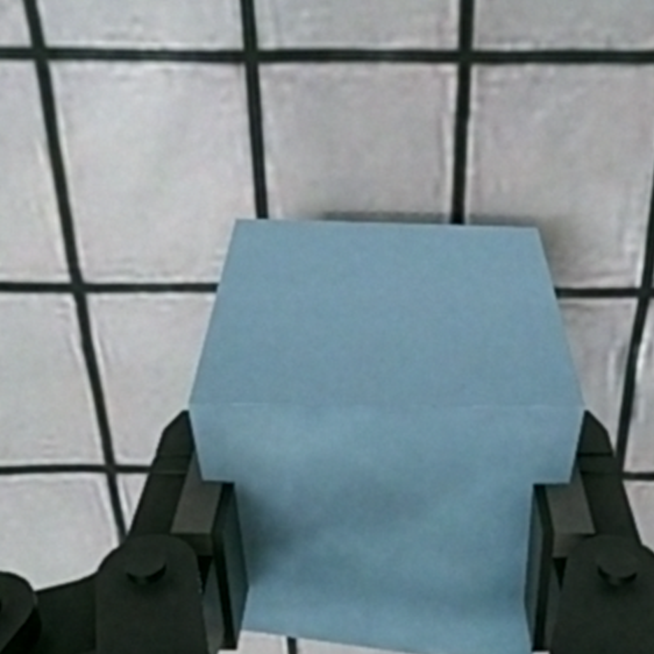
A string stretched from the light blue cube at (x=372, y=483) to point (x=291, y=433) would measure 1.3 centimetres.
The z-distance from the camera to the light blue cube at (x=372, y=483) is 14.0 centimetres.
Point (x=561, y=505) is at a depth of 13.5 centimetres.
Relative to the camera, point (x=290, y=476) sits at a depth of 14.0 centimetres.
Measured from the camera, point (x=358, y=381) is 13.7 centimetres away.
